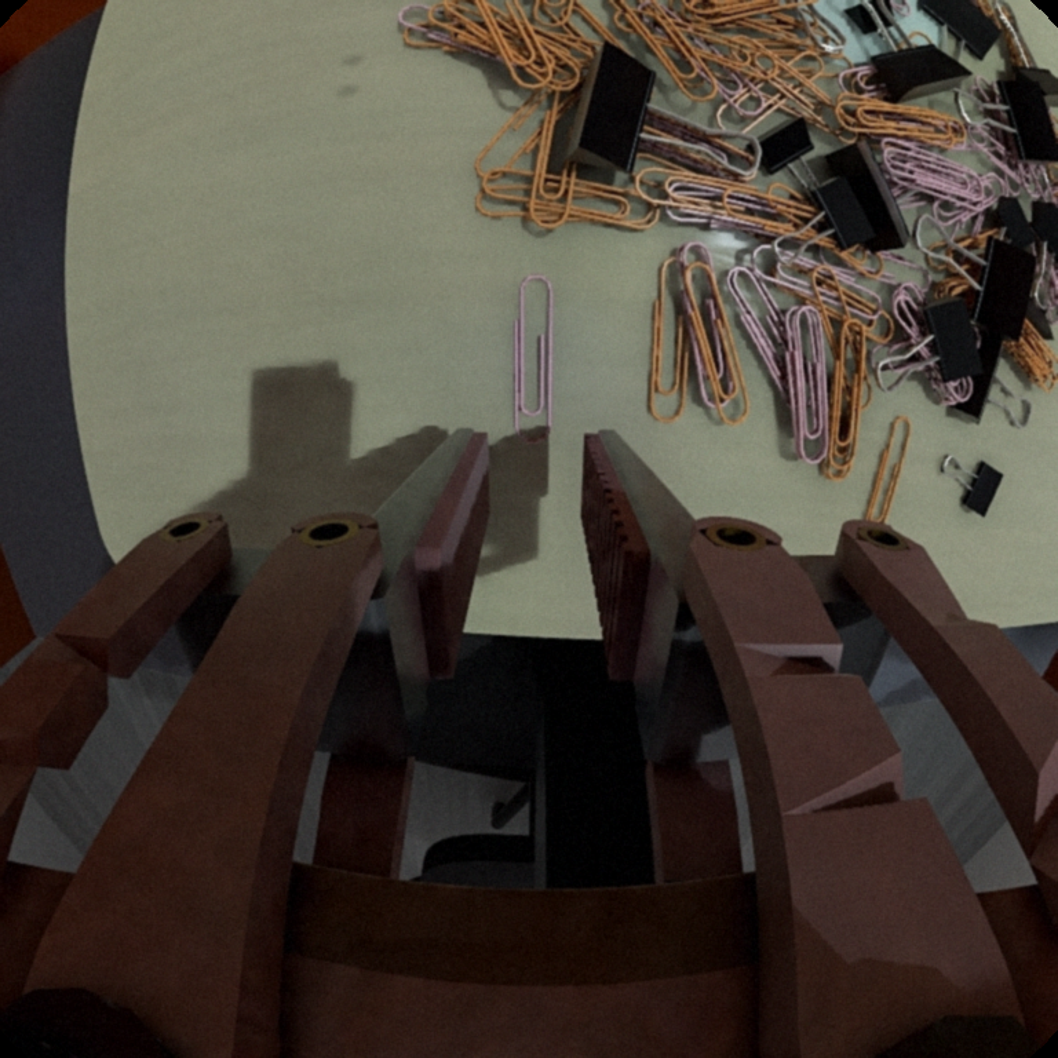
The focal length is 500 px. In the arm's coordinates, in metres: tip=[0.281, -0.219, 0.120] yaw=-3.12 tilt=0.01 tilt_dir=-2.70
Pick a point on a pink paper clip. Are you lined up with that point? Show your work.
Pink paper clip: pixel (518, 394)
Where the gripper would land: (535, 437)
Offset right in the image: about -0.005 m
Offset up in the image: about 0.013 m
Image right, in the arm's axes = (cos(yaw), sin(yaw)) = (cos(-3.12), sin(-3.12)) = (-1.000, -0.022)
Image up, in the arm's axes = (-sin(yaw), cos(yaw)) = (0.022, -1.000)
Move = offset right * image right + offset up * image up = -0.005 * (-1.000, -0.022) + 0.013 * (0.022, -1.000) = (0.005, -0.013) m
Target = tip + move = (0.281, -0.219) + (0.005, -0.013) = (0.286, -0.232) m
Length of the move = sqrt(0.005^2 + (-0.013)^2) = 0.014 m
Lined up (within 0.02 m)? 0.014 < 0.02, so yes
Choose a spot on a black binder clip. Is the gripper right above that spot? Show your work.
Black binder clip: pixel (897, 98)
Where the gripper would land: (535, 437)
Offset right in the image: about 0.111 m
Offset up in the image: about 0.122 m
Image right, in the arm's axes = (cos(yaw), sin(yaw)) = (cos(-3.12), sin(-3.12)) = (-1.000, -0.022)
Image up, in the arm's axes = (-sin(yaw), cos(yaw)) = (0.022, -1.000)
Move = offset right * image right + offset up * image up = 0.111 * (-1.000, -0.022) + 0.122 * (0.022, -1.000) = (-0.108, -0.124) m
Target = tip + move = (0.281, -0.219) + (-0.108, -0.124) = (0.173, -0.343) m
Length of the move = sqrt((-0.108)^2 + (-0.124)^2) = 0.164 m
Lined up (within 0.02 m)? 0.164 >= 0.02, so no
